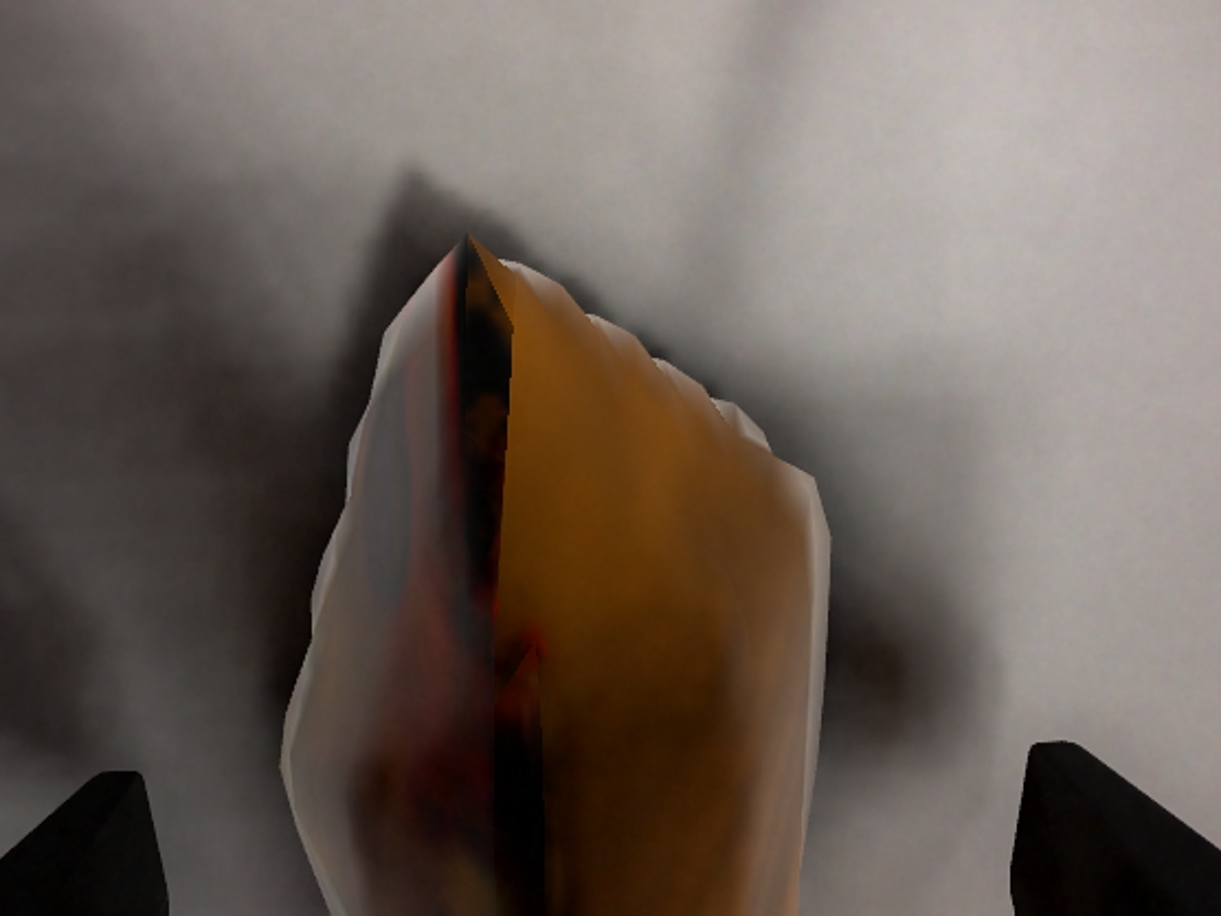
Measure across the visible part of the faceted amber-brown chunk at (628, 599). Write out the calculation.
Real size ≈ 3.4 cm
Edge pixels: (320, 565), (827, 621)
Apparent size = √((827 − 320)² + (621 − 565)²) = 510 px
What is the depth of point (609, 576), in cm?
8.2
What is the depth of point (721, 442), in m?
0.10
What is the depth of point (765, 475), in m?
0.10
